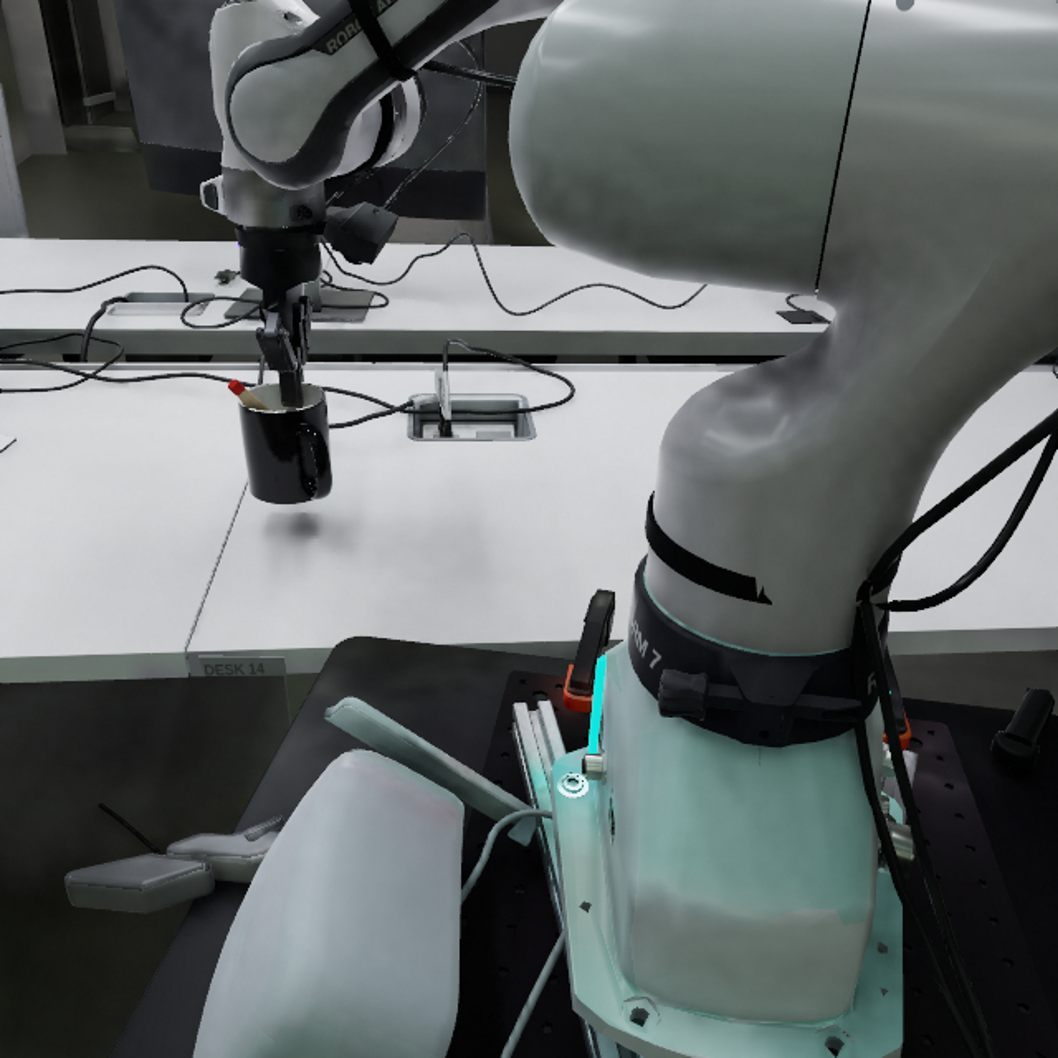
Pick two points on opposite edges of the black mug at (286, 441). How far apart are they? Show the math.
True size ≈ 8.2 cm
Endpoints: (243, 446), (330, 438)
Size in the image = √((330 - 243)² + (446 - 438)²) = 87 px
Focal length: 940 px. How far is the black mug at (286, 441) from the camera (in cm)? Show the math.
Distance = focal length · true size / size in the image = 940 · 8.2 / 87 = 88.6 cm
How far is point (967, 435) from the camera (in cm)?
123.9
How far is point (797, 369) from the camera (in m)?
0.381
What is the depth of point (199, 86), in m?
1.502
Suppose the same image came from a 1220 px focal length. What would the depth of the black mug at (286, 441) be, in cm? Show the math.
Distance = focal length · true size / size in the image = 1220 · 8.2 / 87 = 115.0 cm
